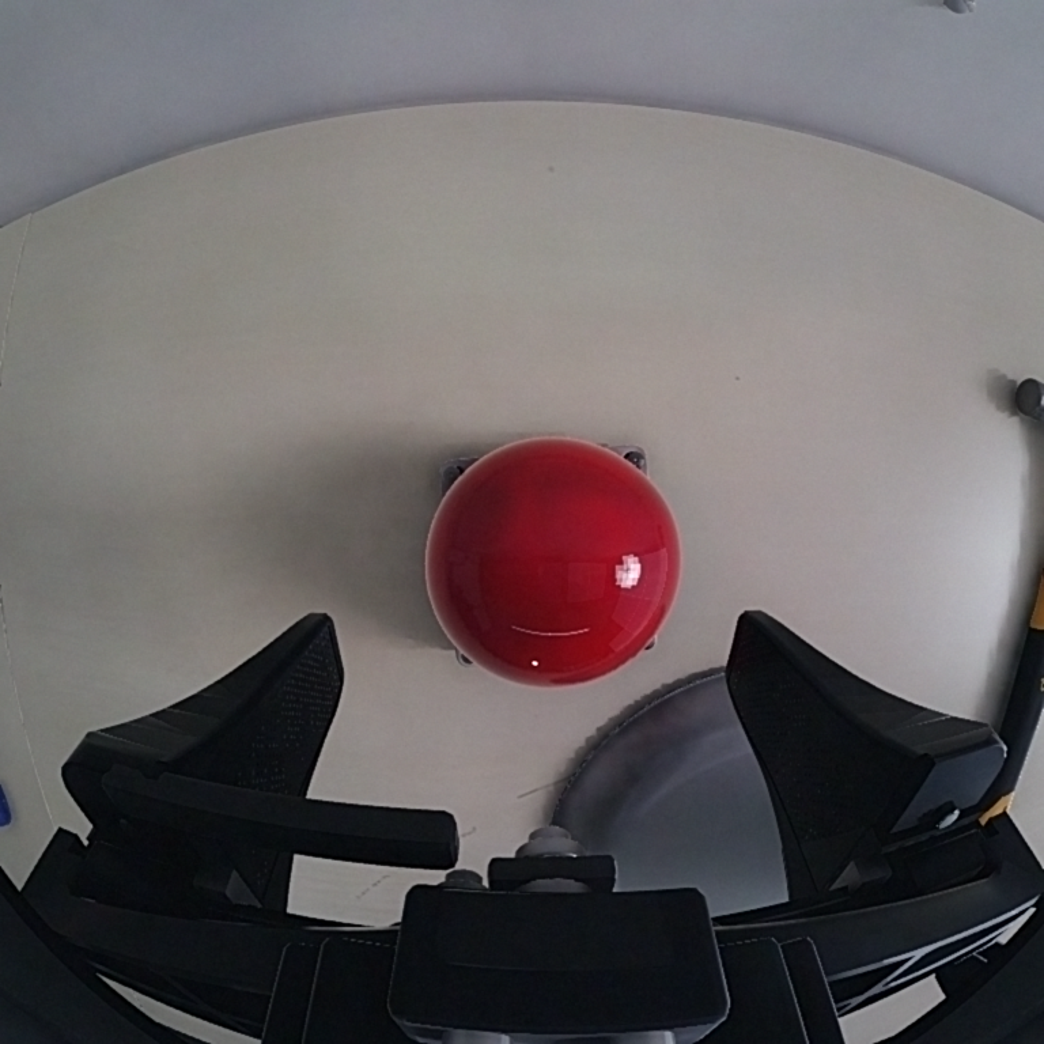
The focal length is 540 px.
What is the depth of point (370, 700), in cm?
23.8
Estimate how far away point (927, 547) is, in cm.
22.8
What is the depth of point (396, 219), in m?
0.23
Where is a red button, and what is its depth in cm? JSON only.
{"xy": [530, 538], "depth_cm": 15.7}
